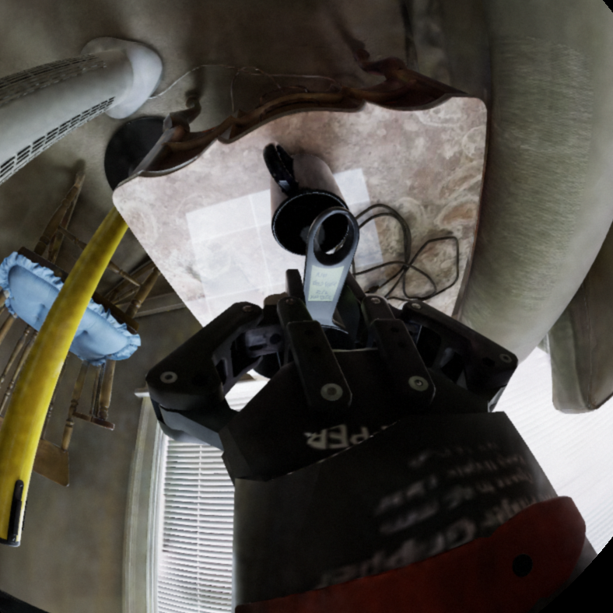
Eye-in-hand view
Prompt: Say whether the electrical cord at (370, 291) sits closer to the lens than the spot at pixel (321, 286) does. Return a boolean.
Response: false

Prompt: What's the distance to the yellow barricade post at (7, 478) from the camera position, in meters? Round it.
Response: 0.20 m

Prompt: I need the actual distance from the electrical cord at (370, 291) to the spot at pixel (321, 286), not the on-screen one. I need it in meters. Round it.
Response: 0.38 m

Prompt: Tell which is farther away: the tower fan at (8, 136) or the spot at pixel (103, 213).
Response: the spot at pixel (103, 213)

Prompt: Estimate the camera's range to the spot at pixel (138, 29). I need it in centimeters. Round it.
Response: 44 cm

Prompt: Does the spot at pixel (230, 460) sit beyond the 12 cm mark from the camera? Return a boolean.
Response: false

